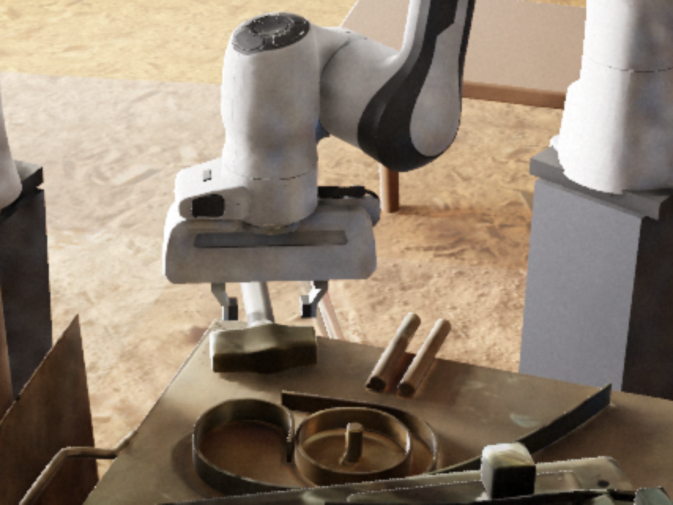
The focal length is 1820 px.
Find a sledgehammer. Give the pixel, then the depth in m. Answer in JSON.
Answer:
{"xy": [295, 349], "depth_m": 1.676}

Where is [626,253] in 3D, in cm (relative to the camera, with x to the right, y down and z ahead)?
(32.2, 0.1, 202.8)

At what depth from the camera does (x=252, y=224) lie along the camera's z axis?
1.671 metres

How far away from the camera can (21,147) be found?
3.119 meters

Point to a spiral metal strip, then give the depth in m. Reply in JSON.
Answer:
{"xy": [369, 418], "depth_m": 1.612}

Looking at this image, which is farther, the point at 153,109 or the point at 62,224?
the point at 153,109

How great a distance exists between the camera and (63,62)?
11.452 ft

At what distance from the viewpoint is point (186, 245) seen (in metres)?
1.683

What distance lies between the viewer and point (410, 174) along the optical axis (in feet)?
9.703

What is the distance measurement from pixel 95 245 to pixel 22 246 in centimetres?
78.1

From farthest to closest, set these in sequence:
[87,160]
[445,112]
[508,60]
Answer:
[87,160]
[508,60]
[445,112]

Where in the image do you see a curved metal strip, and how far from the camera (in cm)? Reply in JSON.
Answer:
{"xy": [287, 420], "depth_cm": 160.0}

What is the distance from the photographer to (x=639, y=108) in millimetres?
1982

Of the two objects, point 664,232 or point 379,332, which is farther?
point 379,332

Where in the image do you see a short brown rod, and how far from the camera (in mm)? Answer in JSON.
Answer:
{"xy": [434, 340], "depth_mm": 1726}

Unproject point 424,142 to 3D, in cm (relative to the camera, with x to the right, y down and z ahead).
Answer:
(7.8, -9.7, 160.7)

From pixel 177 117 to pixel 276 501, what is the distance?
187.1cm

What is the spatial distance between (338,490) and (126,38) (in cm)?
230.6

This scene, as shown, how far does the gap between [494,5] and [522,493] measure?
1.283 metres

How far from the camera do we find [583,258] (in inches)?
81.46

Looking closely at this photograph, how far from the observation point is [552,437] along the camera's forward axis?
1.601m
